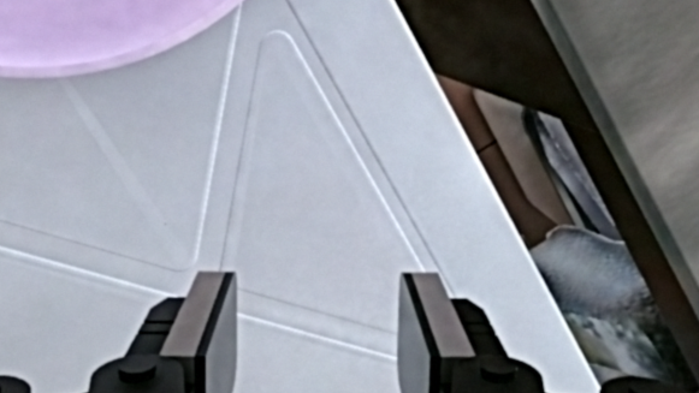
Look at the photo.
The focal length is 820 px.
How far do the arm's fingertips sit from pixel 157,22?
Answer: The fingertips are 10.6 cm from pixel 157,22.
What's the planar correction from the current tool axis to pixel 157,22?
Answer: Move 4.3 cm left and 5.2 cm up.
